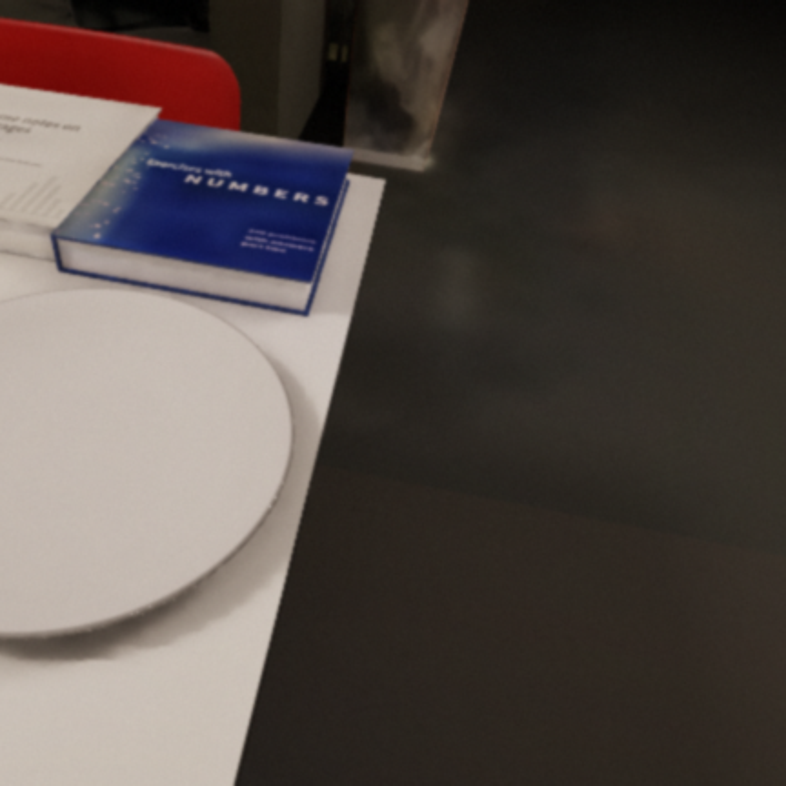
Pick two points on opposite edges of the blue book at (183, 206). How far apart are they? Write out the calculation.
Real span: about 21.9 cm
Edges: (91, 190), (334, 234)
Span in pixels = sqrt((334 - 91)^2 + (234 - 190)^2) = 247 px
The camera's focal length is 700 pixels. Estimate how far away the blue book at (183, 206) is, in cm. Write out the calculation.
Distance from the camera = focal length * real span / span in pixels = 700 * 21.9 / 247 = 62.1 cm
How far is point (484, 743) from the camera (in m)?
1.064
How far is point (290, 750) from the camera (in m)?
1.031
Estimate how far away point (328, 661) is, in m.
1.130
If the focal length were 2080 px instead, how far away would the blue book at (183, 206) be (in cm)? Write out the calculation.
Distance from the camera = focal length * real span / span in pixels = 2080 * 21.9 / 247 = 184.4 cm
